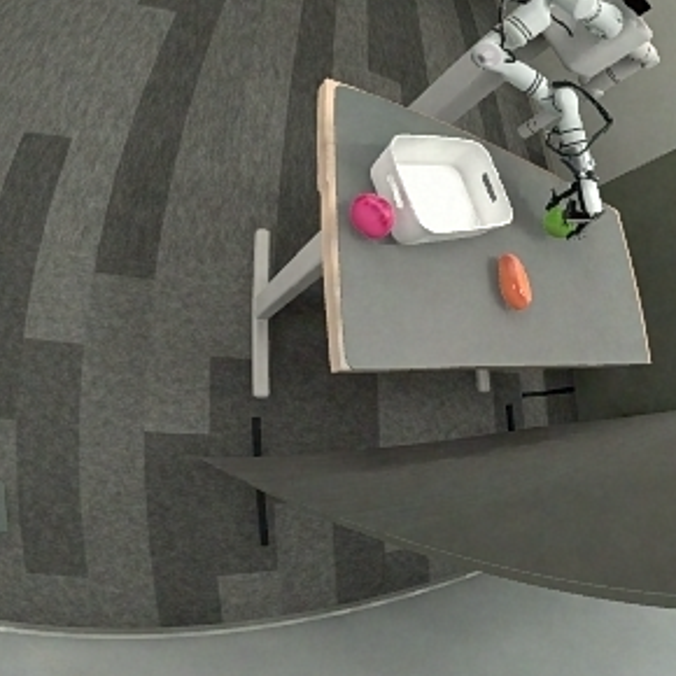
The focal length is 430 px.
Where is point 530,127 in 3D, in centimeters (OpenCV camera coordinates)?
(74.8, -84.3, 143.0)

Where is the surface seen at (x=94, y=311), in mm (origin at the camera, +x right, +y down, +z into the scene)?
(-777, -77, 1209)

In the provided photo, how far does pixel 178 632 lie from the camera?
1.058 m

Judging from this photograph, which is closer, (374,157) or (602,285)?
(374,157)

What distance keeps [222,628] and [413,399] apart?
111.6 cm

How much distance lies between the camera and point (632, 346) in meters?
1.155

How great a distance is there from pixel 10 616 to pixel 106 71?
77.59 inches

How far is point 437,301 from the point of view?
796 millimetres

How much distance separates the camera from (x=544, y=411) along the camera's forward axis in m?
2.026

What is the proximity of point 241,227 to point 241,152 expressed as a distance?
0.329m

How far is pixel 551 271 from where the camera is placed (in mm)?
1001

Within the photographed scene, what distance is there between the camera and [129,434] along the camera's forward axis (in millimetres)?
1190

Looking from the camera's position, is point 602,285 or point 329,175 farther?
point 602,285

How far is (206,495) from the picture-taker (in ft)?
4.118

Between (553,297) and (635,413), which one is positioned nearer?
(553,297)

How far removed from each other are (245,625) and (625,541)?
1348 mm

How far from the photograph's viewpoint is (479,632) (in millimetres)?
1038
